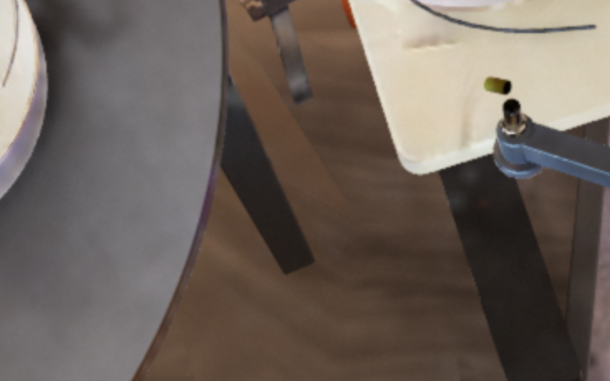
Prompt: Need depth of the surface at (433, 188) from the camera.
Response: The surface at (433, 188) is at a depth of 2.56 m.

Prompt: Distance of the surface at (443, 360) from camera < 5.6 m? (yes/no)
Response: yes

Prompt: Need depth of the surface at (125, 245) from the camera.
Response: The distance from the camera to the surface at (125, 245) is 1.76 m.

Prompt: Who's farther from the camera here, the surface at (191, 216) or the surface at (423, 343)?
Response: In terms of distance to the camera, between the surface at (191, 216) and the surface at (423, 343) the larger belongs to the surface at (423, 343).

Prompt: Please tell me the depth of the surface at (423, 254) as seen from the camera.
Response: The distance between the camera and the surface at (423, 254) comes out to 2.53 m.

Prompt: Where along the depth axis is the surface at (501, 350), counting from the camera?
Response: The camera sees the surface at (501, 350) at a depth of 2.37 m.

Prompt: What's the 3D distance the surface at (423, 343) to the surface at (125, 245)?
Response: In the real scene, the surface at (423, 343) and the surface at (125, 245) are separated by 0.79 m, point to point.

